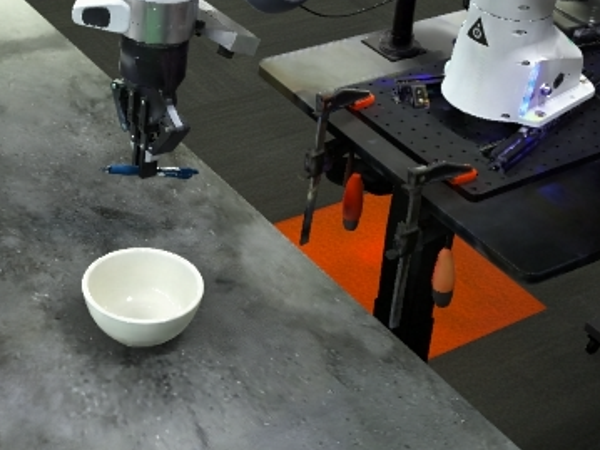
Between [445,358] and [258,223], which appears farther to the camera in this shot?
[445,358]

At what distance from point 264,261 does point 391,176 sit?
0.834ft

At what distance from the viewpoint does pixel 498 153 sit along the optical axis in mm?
1648

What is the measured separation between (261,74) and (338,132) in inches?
7.60

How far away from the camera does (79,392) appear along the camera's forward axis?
1279 millimetres

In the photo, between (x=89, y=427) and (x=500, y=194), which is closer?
(x=89, y=427)

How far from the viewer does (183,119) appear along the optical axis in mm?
1358

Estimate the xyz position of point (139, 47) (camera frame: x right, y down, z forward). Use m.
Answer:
(-0.170, -0.188, 1.316)

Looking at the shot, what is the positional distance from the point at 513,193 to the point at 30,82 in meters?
0.707

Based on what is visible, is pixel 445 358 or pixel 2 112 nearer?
pixel 2 112

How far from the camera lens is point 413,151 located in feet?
5.508

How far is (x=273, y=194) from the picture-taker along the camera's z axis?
3.378 metres

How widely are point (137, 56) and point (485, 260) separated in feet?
6.677

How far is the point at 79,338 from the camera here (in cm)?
134.8

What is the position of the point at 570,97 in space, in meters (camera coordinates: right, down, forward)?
(0.374, -0.176, 1.744)

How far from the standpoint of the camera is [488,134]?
5.689ft

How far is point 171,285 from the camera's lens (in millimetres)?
1395
